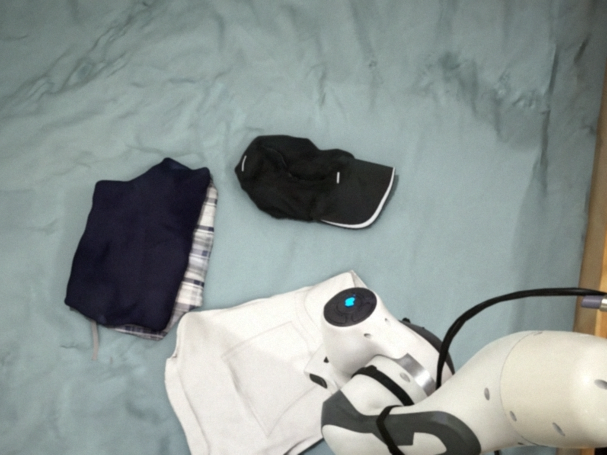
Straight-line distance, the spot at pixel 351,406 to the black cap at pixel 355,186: 0.57 m.
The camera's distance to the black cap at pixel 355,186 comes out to 1.53 m.
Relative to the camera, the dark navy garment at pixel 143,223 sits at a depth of 1.50 m.
